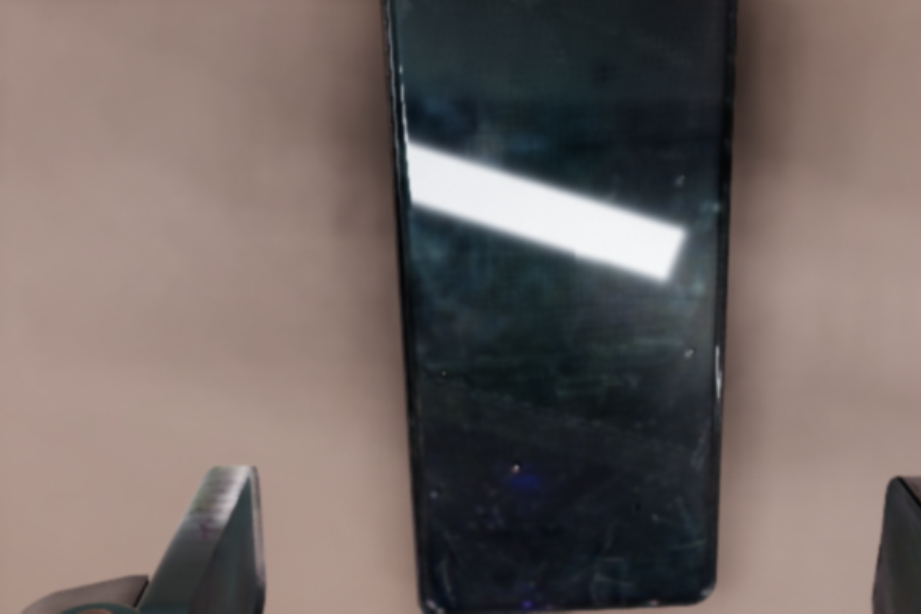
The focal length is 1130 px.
- what's the forward distance to the spot at pixel (55, 399) from the fingertips along the approach axis
Write numbers in words.
- ten centimetres
- how far in front of the tool tip is the spot at pixel (152, 96), along the approach
Write numbers in words.
- ten centimetres
- How far above or below the gripper's pointing line is the spot at pixel (152, 96) in the wrist camera image? Write numbers in words.
- up five centimetres
